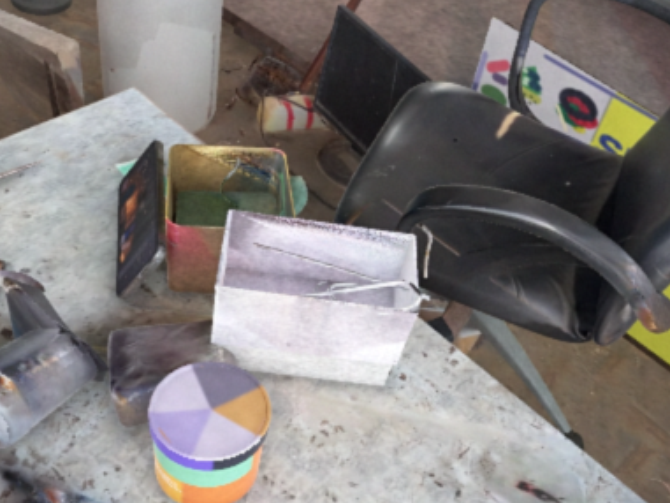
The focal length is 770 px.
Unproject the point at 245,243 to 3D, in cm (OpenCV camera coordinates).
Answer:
(-8.6, -0.6, 74.1)

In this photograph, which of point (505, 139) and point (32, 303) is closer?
point (32, 303)

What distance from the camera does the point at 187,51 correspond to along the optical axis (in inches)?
81.47

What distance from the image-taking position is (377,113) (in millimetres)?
2114

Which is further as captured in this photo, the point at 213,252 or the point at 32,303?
the point at 213,252

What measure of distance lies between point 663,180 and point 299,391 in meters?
0.869

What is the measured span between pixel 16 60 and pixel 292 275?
150.8 cm

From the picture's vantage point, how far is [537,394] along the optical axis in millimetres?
1682

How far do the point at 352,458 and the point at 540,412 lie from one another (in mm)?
1209

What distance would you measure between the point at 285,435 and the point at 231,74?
1.996 metres

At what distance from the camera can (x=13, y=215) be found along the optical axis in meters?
0.829

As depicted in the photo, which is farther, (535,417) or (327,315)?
(535,417)

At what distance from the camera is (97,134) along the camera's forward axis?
940 millimetres

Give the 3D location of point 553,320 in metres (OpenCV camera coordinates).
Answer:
(0.381, 0.123, 1.324)

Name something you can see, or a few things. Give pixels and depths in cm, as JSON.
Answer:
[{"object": "white box", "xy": [284, 284], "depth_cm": 76.1}, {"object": "blue grey cylinder", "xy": [23, 364], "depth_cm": 61.6}, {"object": "colorful round can", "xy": [174, 484], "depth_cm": 60.9}]

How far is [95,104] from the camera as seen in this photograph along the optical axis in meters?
0.978

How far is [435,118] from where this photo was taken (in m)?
1.606

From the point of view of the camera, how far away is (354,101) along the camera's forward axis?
7.129 ft
